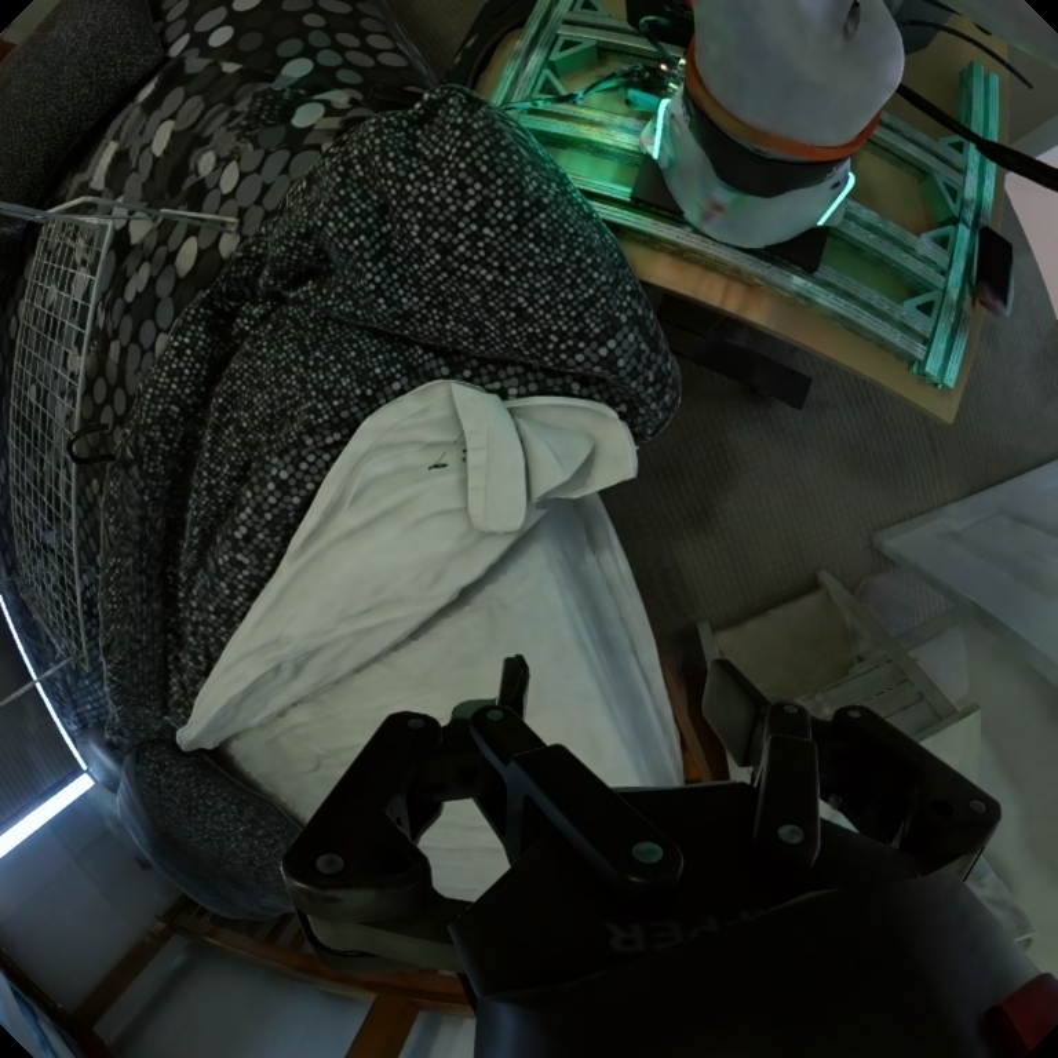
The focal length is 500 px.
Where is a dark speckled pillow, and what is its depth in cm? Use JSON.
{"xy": [189, 830], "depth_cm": 58.8}
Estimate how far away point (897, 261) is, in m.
0.315
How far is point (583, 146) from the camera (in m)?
0.371
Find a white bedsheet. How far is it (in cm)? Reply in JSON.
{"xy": [382, 559], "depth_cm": 46.6}
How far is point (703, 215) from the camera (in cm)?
32.6
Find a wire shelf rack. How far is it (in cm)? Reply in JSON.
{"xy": [73, 660], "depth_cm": 46.0}
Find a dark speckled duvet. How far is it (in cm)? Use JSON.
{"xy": [361, 273], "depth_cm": 35.3}
